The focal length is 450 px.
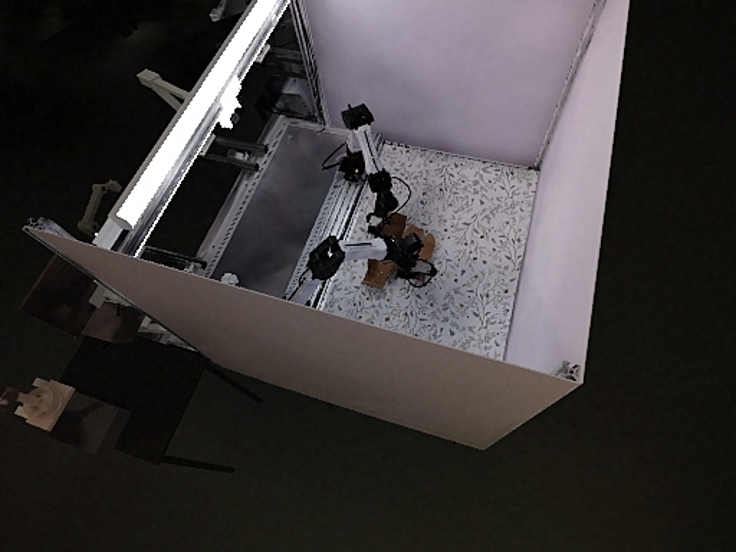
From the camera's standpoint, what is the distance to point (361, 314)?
176.0 centimetres

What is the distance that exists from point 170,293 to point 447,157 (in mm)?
1449

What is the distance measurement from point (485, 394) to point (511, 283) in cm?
93.1

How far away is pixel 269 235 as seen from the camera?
6.435ft

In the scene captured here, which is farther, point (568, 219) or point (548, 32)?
point (548, 32)

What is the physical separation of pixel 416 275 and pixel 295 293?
45.7cm

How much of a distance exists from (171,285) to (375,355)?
1.467ft

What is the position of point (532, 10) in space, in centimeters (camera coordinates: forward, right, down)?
(145.0, 52.8, -85.1)

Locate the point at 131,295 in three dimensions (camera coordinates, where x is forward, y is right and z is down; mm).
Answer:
(1159, -606, 50)

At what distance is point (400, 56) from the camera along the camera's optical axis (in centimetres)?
176.3

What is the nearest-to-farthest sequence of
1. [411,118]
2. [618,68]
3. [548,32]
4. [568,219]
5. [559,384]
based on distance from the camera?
[559,384], [618,68], [568,219], [548,32], [411,118]

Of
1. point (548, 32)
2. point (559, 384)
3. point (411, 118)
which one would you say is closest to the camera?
point (559, 384)

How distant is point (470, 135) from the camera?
2.004 metres

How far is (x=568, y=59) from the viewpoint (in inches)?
61.18

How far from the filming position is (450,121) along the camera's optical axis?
1.968 metres

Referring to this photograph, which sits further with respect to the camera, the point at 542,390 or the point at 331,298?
the point at 331,298

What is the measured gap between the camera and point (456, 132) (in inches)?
79.39

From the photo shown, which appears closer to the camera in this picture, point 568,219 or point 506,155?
point 568,219

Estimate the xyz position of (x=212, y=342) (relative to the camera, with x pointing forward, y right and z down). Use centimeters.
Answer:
(139.5, -48.1, 20.6)

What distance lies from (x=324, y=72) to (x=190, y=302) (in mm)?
1347

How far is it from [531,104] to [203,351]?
1.548 meters

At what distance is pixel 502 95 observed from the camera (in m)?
1.767

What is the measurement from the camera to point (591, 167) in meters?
0.984
